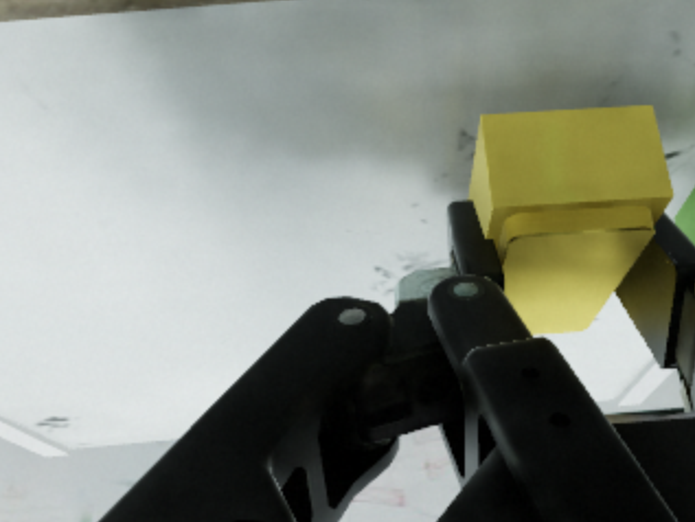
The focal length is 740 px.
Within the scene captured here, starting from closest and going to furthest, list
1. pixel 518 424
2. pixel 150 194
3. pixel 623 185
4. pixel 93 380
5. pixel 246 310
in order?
pixel 518 424 < pixel 623 185 < pixel 150 194 < pixel 246 310 < pixel 93 380

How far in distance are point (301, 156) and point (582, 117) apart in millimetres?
63

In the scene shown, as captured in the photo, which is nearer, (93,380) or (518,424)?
(518,424)

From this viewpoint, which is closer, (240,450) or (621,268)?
(240,450)

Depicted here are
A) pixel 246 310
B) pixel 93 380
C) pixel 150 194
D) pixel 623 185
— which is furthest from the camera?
pixel 93 380

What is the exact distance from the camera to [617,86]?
0.484 ft

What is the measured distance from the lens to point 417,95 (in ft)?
0.486

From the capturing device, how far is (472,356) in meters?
0.094

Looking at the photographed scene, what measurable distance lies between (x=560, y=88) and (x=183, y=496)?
0.108m

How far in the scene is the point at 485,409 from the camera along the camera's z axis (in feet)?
0.292

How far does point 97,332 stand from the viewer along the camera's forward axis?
9.94 inches

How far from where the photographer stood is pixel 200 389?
317mm

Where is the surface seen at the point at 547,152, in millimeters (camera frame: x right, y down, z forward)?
(36, -19, 130)

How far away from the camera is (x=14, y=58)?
0.135m

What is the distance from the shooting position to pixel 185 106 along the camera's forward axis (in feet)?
0.488

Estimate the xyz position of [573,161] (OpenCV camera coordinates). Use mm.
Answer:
(40, -18, 129)

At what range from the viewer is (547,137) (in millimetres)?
131

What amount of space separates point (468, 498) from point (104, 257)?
148 mm

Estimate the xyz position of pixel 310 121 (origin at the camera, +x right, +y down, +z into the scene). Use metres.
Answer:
(-0.008, -0.029, 0.155)

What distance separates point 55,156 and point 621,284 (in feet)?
0.403

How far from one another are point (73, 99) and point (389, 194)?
7.4cm

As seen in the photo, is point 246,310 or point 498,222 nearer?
point 498,222

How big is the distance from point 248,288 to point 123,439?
0.651 ft
